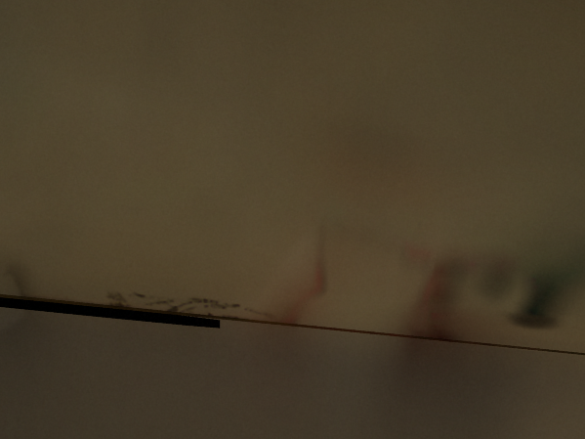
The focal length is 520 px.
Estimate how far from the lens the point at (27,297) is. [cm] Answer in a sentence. Looking through the camera, the point at (27,297) is about 63.0 cm away.
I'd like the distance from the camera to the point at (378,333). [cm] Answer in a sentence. Relative to the camera, the point at (378,333) sits at a depth of 59.0 cm.
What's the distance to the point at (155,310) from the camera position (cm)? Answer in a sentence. The depth at the point at (155,310) is 61.5 cm.
